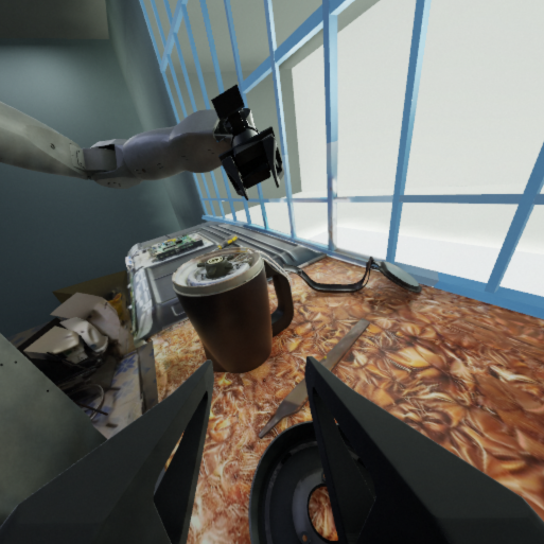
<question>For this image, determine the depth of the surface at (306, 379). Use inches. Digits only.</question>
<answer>4</answer>
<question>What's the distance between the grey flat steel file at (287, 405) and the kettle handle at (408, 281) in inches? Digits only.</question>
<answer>15</answer>
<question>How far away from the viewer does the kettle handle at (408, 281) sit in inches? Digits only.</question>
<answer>19</answer>
